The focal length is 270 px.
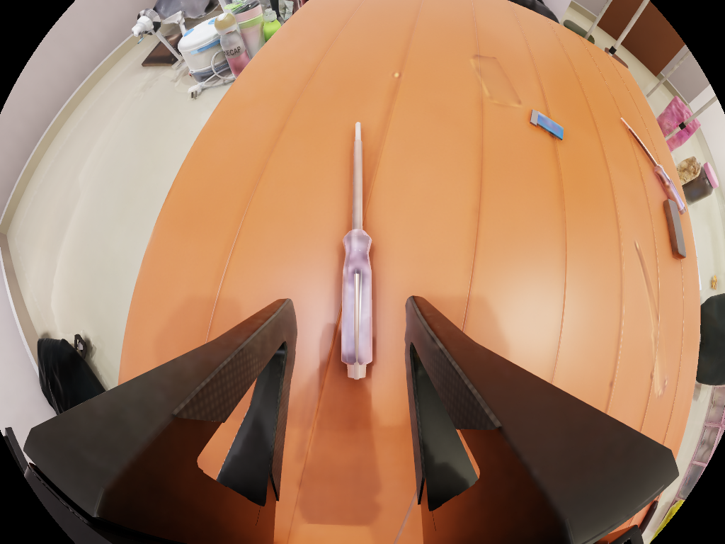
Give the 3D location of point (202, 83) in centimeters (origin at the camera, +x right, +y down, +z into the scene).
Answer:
(-56.4, -66.3, 67.8)

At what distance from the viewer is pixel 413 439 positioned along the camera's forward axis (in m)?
0.07

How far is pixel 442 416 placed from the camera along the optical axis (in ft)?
0.21

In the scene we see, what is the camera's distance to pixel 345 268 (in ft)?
0.37

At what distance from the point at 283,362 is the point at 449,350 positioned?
4.9 cm

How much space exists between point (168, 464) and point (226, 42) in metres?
0.96

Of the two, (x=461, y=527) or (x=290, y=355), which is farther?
(x=290, y=355)

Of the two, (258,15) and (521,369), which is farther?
(258,15)

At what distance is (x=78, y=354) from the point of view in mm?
471

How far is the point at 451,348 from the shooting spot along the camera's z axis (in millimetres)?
49

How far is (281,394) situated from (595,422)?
0.07 meters

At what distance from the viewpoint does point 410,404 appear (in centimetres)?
7.3

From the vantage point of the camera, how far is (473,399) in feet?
0.11

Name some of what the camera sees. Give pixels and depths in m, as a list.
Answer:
- purple screwdriver [353, 324]: 0.106 m
- rice cooker [209, 57]: 0.586 m
- long screwdriver [647, 152]: 0.145 m
- bottle [233, 51]: 0.579 m
- black bag [76, 376]: 0.418 m

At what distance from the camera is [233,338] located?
0.172 feet

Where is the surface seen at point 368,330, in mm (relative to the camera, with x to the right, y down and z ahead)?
(2, 23, 107)

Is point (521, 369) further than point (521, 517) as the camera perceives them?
Yes

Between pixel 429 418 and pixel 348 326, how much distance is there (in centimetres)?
5.1
